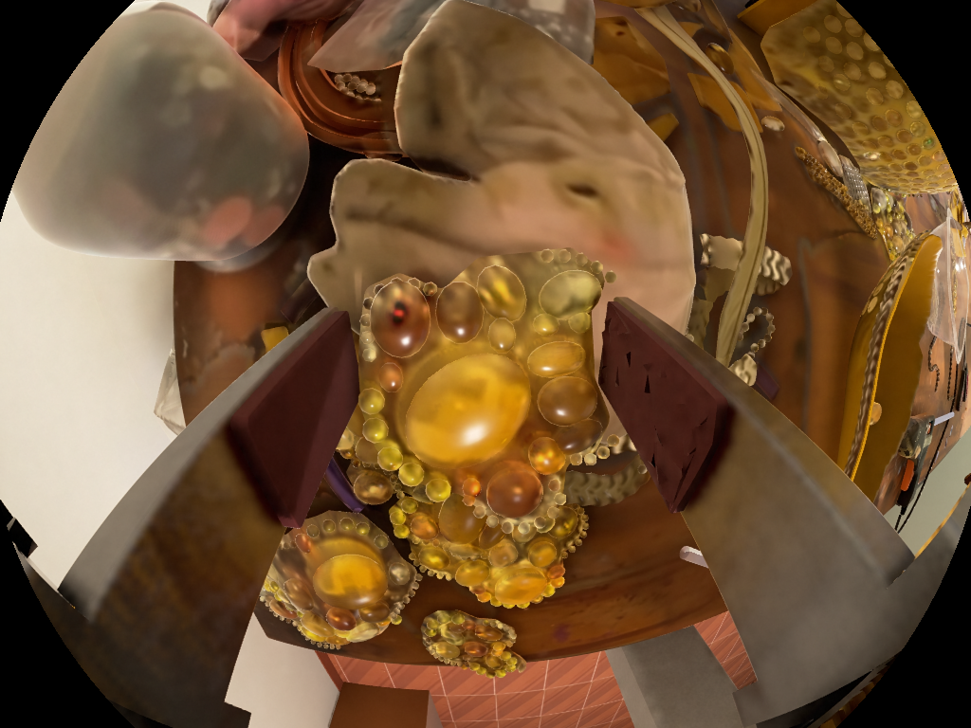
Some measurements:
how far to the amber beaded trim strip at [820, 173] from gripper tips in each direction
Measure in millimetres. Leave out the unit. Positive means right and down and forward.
[+208, -82, +79]
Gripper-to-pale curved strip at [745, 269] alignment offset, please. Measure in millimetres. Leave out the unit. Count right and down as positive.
[+110, -16]
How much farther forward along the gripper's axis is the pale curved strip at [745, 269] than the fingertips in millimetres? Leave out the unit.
42
